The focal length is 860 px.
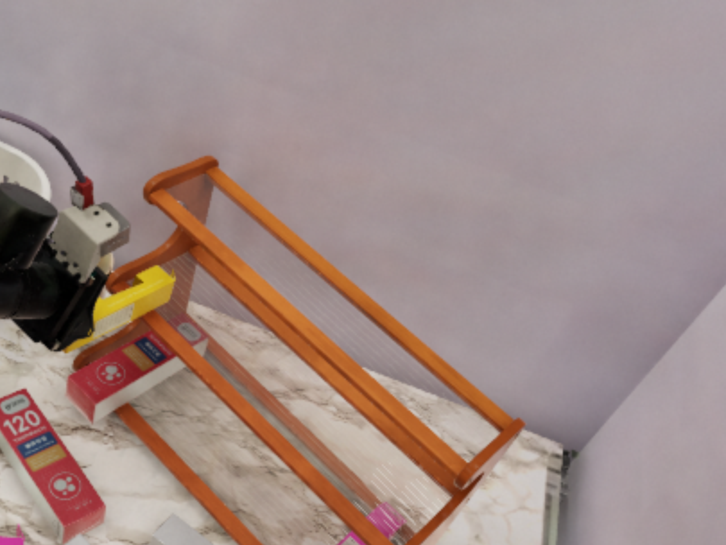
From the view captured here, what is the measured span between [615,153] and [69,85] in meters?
0.67

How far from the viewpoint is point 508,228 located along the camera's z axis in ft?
3.54

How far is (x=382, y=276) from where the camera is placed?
117.4 centimetres

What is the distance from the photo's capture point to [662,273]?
1.07 metres

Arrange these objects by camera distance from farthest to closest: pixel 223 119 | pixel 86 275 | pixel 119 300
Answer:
pixel 223 119 → pixel 119 300 → pixel 86 275

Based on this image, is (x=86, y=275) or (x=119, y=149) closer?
(x=86, y=275)

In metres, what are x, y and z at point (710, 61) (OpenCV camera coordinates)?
(0.346, -0.210, 0.899)

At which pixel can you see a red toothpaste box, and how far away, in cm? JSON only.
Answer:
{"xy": [76, 515], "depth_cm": 94.7}

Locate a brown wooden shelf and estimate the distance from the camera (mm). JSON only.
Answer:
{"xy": [275, 404], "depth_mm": 998}

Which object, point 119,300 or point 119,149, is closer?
point 119,300

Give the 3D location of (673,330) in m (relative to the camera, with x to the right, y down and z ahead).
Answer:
(0.395, 0.076, 1.129)

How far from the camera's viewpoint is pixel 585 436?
1.29 m

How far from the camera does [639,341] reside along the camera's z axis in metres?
1.15

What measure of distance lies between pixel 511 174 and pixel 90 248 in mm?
495

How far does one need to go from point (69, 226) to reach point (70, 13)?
0.33 metres

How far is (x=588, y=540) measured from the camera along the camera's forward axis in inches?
45.70

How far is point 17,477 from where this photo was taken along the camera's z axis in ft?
3.28

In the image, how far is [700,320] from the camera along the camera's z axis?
109.6 centimetres

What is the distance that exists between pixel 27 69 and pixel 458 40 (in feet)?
1.78
